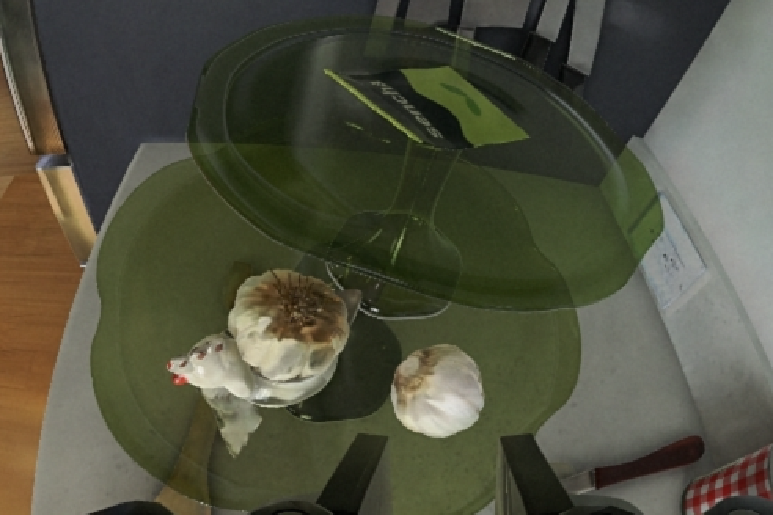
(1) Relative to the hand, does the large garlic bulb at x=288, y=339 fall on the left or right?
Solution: Left!
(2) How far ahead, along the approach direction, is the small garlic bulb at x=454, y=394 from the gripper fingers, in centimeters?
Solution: About 10.1 cm along the axis.
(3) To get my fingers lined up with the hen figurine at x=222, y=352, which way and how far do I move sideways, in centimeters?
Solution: 8.7 cm to the left.
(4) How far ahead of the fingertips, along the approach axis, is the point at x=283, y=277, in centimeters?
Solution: Looks like 9.1 cm.
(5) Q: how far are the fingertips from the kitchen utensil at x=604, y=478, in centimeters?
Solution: 31.0 cm away.
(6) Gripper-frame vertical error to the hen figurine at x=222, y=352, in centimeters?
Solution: It's 1.6 cm up.
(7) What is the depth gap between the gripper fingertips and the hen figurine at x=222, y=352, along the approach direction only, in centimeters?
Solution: Around 6.8 cm forward.
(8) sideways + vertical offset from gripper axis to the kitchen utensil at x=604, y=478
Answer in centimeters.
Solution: It's 13.9 cm to the right and 12.3 cm down in the gripper's frame.
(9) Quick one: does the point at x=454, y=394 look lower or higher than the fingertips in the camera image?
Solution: In the camera image, the point at x=454, y=394 appears higher than the fingertips.
